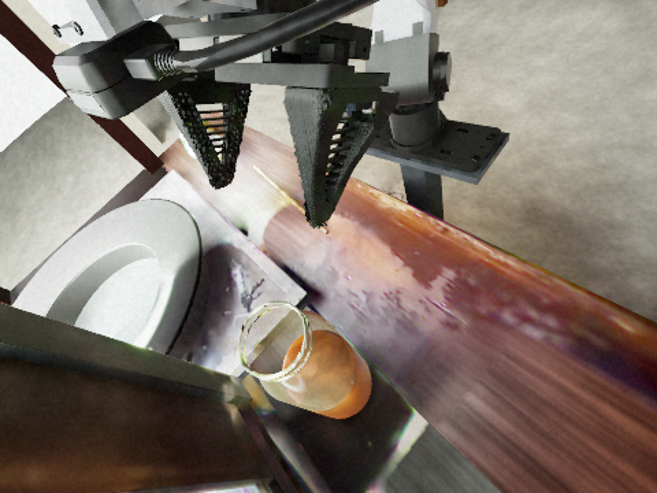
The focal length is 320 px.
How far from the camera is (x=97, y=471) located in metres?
0.149

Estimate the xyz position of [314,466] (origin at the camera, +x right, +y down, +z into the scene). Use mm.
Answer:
(-16, 218, 316)

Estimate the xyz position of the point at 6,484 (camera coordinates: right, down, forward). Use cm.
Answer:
(-12.8, 9.4, 11.2)

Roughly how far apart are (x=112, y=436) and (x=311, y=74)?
219 mm

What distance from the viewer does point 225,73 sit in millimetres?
149

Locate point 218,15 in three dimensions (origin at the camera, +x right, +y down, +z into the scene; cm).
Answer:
(-5.3, -11.0, 14.6)

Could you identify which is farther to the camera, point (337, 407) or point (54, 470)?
point (337, 407)

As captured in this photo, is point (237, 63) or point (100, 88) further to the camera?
point (237, 63)

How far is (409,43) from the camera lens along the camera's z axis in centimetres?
33.5

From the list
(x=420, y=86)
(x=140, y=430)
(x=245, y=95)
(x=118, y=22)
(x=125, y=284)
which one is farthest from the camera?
(x=125, y=284)

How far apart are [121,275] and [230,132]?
1.594 feet

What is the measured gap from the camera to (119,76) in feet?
0.369

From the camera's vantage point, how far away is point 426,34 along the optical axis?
32.7 cm

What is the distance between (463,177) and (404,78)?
0.147 metres

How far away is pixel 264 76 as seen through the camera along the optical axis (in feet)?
0.446

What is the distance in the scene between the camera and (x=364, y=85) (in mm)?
142

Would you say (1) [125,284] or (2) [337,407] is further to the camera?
(1) [125,284]

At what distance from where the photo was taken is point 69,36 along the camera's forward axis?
114 millimetres

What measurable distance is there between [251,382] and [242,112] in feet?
0.988

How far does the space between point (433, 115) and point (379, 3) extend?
0.144 metres

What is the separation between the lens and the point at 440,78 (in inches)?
13.92

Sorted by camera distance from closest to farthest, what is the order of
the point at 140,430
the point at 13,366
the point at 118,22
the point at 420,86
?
the point at 118,22
the point at 13,366
the point at 140,430
the point at 420,86

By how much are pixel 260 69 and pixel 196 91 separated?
88mm
